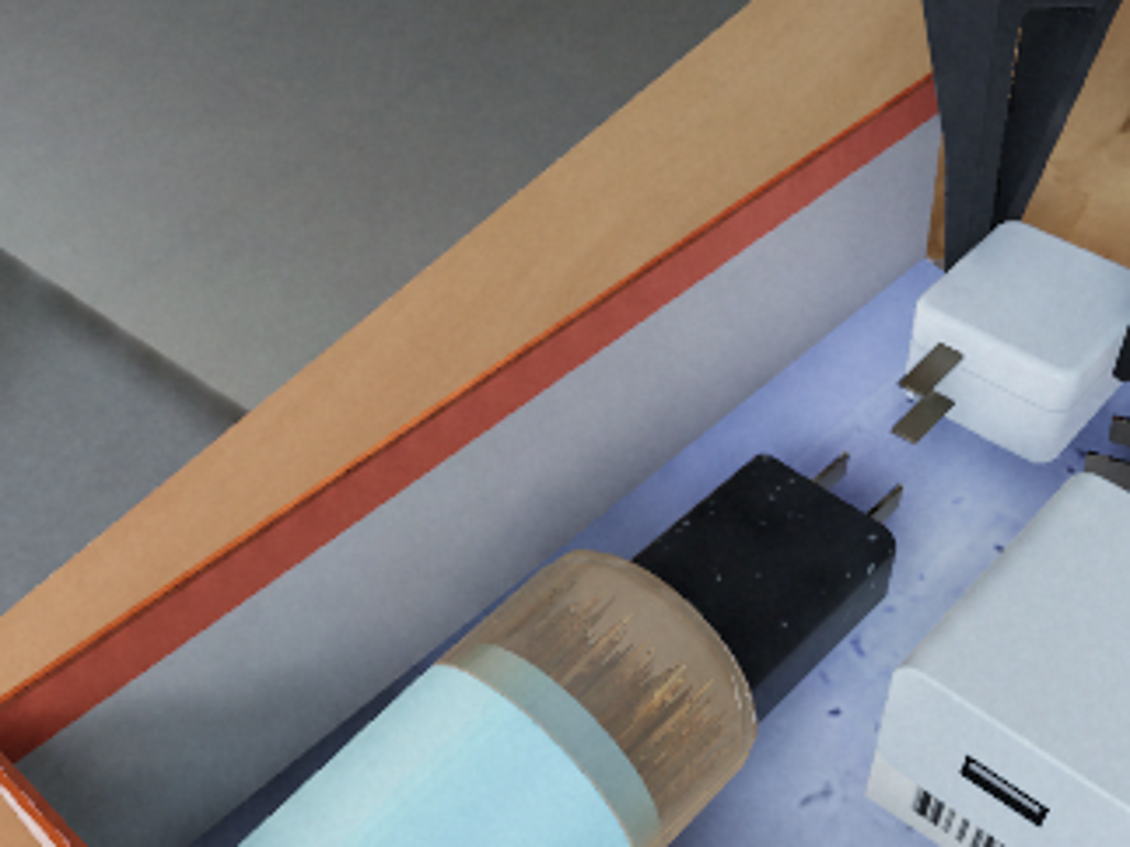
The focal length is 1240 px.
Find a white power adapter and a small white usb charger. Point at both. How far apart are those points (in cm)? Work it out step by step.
White power adapter: at (1121, 698), depth ≈ 15.9 cm
Small white usb charger: at (1044, 295), depth ≈ 24.3 cm
Offset across the image ≈ 7.1 cm
Depth offset = 24.3 - 15.9 = 8.4 cm
Straight-line distance = sqrt(offset across the image^2 + depth offset^2) = sqrt(7.1^2 + 8.4^2) = 11.0 cm
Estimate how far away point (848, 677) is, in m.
0.220
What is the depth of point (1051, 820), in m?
0.161
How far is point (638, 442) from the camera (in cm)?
24.1
